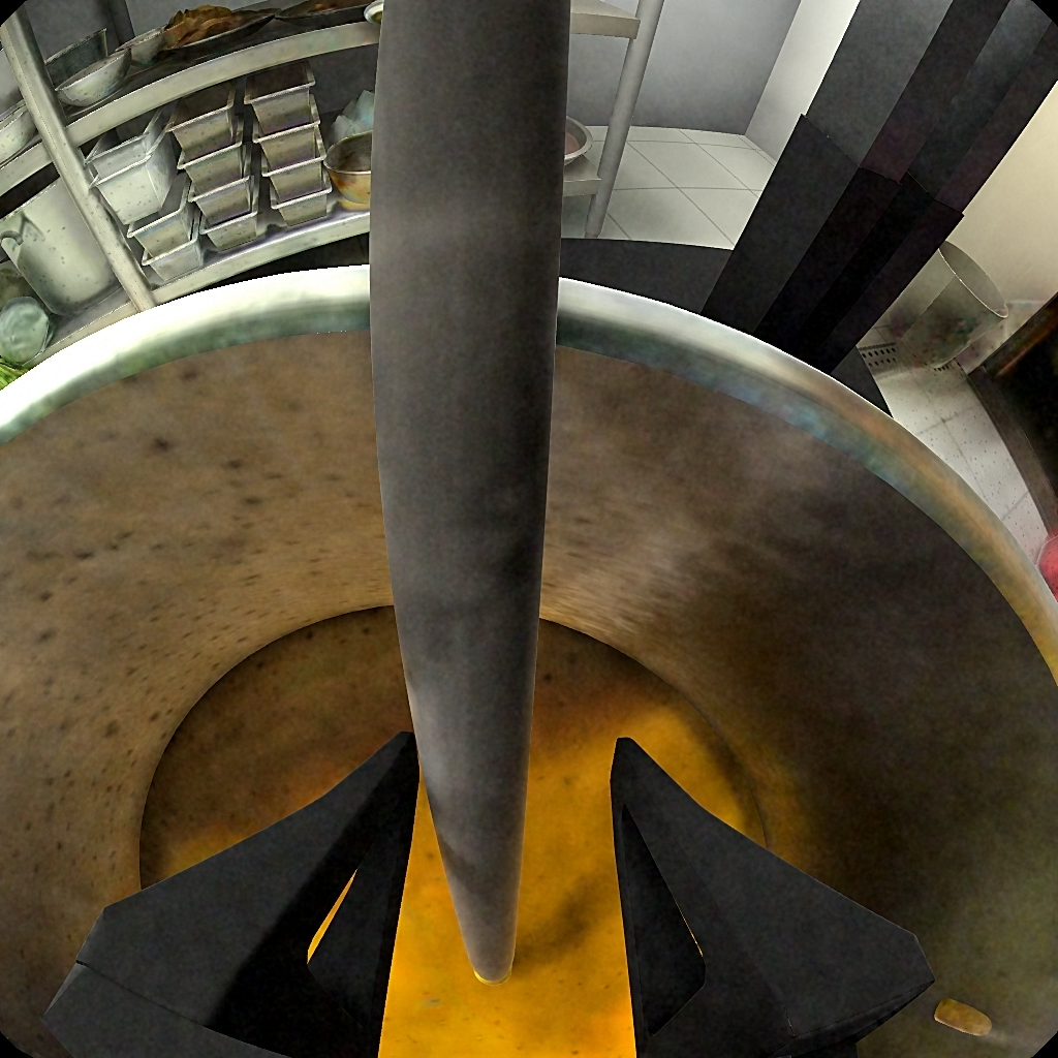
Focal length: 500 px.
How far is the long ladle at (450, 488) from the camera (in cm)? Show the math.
Actual size: about 2.0 cm
Opposite edges: (380, 486), (546, 493)
Size in pixels = sqrt((546 - 380)^2 + (493 - 486)^2) = 166 px
Distance from the camera = focal length * actual size / size in pixels = 500 * 2.0 / 166 = 6.0 cm
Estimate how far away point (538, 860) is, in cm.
21.0
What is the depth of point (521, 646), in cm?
6.7
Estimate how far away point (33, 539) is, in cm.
8.0
